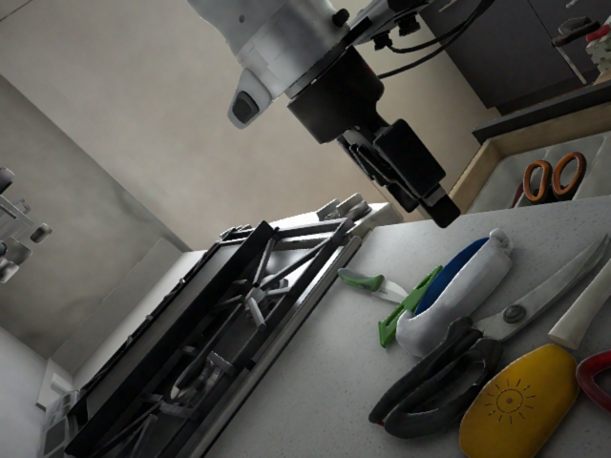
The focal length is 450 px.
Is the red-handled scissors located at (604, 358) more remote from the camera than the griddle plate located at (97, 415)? no
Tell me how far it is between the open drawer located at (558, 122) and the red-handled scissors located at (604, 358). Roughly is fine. about 54 cm
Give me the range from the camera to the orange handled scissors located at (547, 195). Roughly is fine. about 67 cm
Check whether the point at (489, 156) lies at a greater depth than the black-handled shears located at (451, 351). yes
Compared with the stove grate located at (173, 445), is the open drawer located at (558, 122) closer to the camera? no
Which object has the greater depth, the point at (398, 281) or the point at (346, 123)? the point at (398, 281)
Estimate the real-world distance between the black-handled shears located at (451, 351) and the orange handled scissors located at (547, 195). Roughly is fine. about 40 cm
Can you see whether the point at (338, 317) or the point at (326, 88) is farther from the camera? the point at (338, 317)
